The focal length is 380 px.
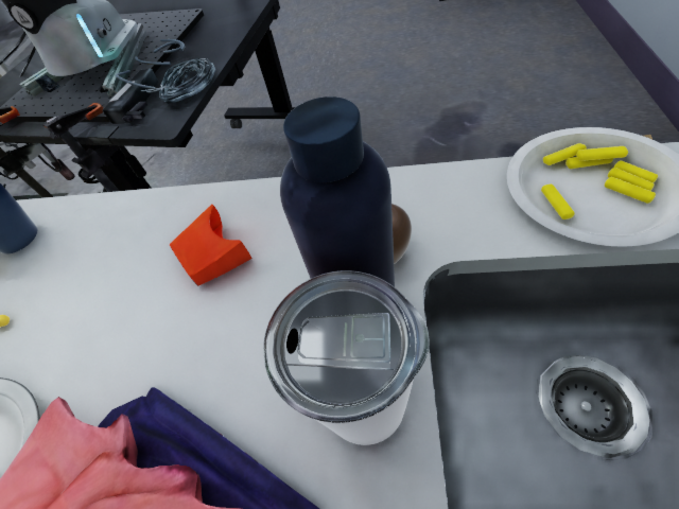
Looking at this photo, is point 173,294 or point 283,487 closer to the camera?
point 283,487

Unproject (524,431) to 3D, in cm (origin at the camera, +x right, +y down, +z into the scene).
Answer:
(21.2, 20.2, 43.1)

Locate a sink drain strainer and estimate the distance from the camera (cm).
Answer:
[582,400], 46.7 cm

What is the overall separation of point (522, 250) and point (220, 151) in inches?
74.33

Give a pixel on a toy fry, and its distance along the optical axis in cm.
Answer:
(622,150), 42.6 cm

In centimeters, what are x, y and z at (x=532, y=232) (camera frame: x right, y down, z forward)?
(20.7, -2.3, 40.6)

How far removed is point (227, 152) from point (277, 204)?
165.8 centimetres

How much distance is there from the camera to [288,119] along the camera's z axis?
20.9cm

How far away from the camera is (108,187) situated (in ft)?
2.695

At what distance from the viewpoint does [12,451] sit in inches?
13.57

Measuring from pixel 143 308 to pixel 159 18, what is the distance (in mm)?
914

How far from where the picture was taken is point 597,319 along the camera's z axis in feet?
1.578

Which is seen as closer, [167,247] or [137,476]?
[137,476]

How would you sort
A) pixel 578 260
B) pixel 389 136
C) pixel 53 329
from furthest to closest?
pixel 389 136 > pixel 53 329 > pixel 578 260

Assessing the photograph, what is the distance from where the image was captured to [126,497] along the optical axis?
0.887ft

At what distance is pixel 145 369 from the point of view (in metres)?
0.376

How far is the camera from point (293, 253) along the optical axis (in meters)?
0.434

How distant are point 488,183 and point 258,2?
88.1cm

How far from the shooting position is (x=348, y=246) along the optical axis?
240 mm
